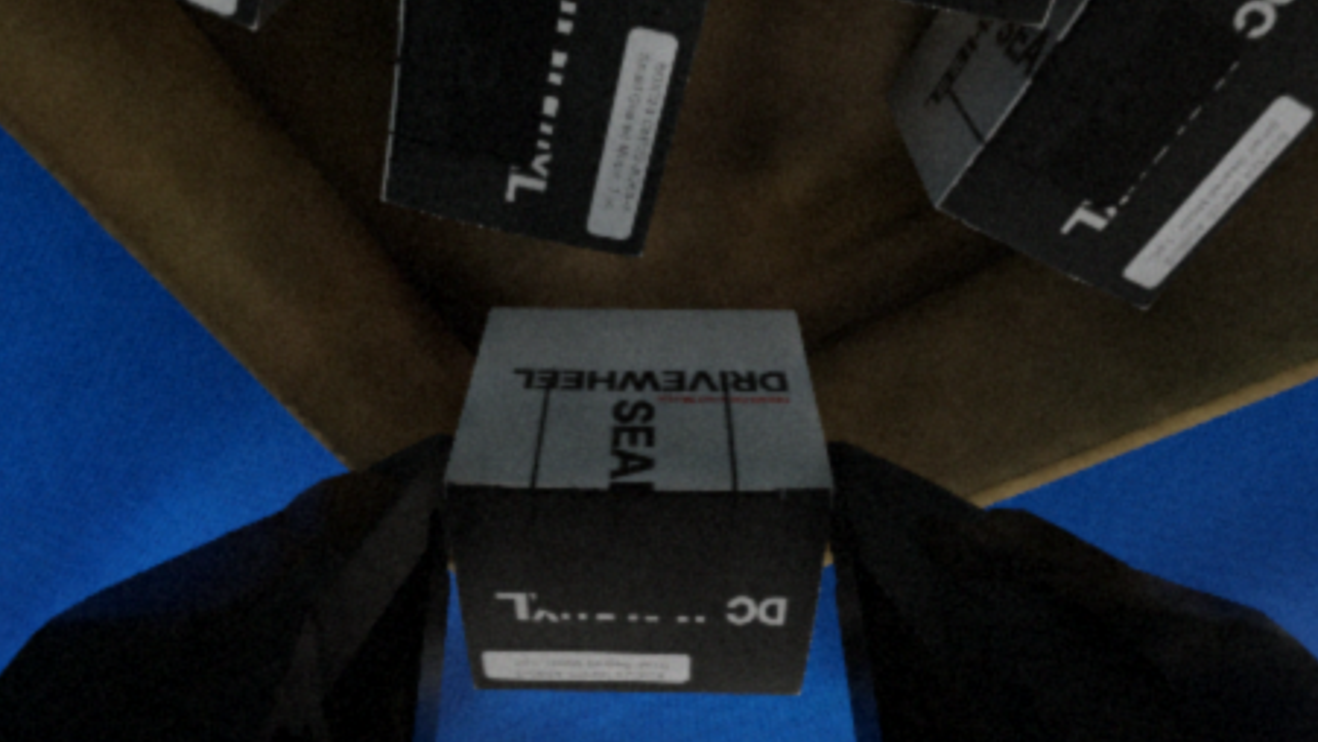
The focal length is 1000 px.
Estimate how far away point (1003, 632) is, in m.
0.090
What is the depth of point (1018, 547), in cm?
10.6
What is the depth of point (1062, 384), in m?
0.201
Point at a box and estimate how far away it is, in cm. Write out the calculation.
Pixel: (691, 541)
Edges: (444, 499), (832, 503)
Apparent size = sqrt((832 - 444)^2 + (503 - 499)^2) = 388 px
Actual size: about 5.8 cm
Depth = focal length * actual size / apparent size = 1000 * 5.8 / 388 = 14.9 cm
